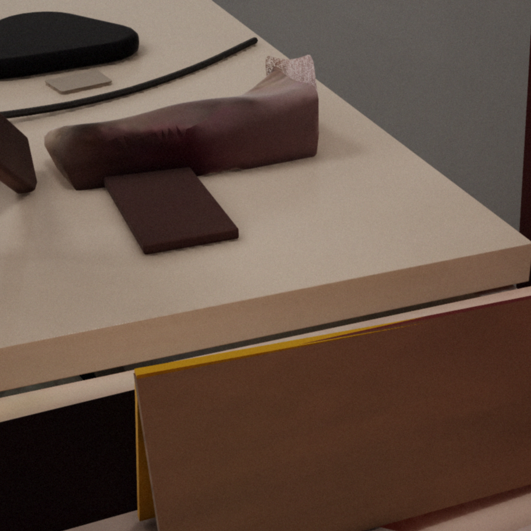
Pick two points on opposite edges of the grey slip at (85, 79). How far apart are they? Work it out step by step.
Actual span ≈ 3.3 cm
Edges: (51, 86), (105, 76)
Span in the image = √((105 − 51)² + (86 − 76)²) = 55 px
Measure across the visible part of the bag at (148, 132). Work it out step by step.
Actual span ≈ 12.8 cm
Edges: (48, 152), (318, 101)
Span in the image = √((318 − 48)² + (152 − 101)²) = 275 px
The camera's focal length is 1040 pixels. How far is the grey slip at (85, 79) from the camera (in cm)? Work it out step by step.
Depth = focal length × actual span ÷ span in the image = 1040 × 3.3 ÷ 55 = 62.4 cm
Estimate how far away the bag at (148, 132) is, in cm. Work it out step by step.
Depth = focal length × actual span ÷ span in the image = 1040 × 12.8 ÷ 275 = 48.4 cm
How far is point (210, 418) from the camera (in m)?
0.254
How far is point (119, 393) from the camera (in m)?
0.356
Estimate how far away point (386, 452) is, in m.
0.283
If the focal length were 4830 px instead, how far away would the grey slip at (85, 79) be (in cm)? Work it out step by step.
Depth = focal length × actual span ÷ span in the image = 4830 × 3.3 ÷ 55 = 289.8 cm
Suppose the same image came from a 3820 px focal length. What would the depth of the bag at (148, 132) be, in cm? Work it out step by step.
Depth = focal length × actual span ÷ span in the image = 3820 × 12.8 ÷ 275 = 177.8 cm
